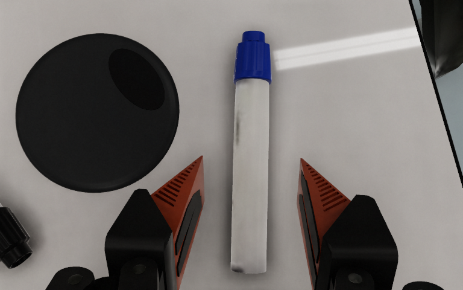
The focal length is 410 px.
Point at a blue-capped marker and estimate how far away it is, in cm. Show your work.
Pixel: (248, 261)
Endpoints: (249, 273), (253, 30)
Apparent size = sqrt((253 - 249)**2 + (273 - 30)**2) = 243 px
True size ~ 12.4 cm
Distance = focal length * true size / apparent size = 410 * 12.4 / 243 = 20.9 cm
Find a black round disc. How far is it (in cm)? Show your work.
Pixel: (64, 125)
Endpoints: (15, 112), (179, 112)
Apparent size = 179 - 15 = 164 px
True size ~ 9.0 cm
Distance = focal length * true size / apparent size = 410 * 9.0 / 164 = 22.5 cm
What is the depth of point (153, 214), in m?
0.147
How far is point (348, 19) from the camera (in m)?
0.241
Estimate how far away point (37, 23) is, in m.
0.239
